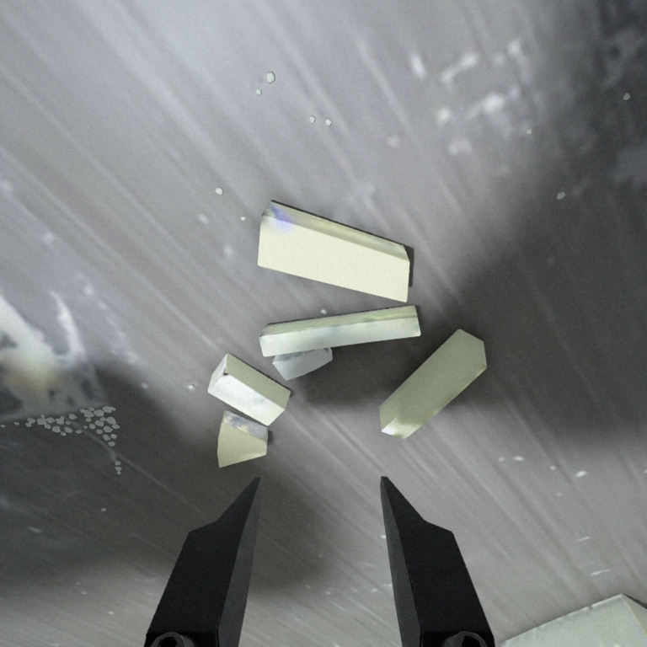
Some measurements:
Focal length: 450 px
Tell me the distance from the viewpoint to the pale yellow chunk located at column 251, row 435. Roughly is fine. 19 centimetres
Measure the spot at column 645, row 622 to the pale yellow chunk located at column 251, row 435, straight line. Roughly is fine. 26 centimetres
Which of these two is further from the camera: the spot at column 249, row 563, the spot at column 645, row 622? the spot at column 645, row 622
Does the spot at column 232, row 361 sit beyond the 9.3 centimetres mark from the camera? yep
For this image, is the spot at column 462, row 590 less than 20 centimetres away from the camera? yep
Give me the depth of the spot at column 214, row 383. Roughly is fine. 17 centimetres
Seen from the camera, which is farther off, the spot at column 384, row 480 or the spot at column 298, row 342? the spot at column 298, row 342
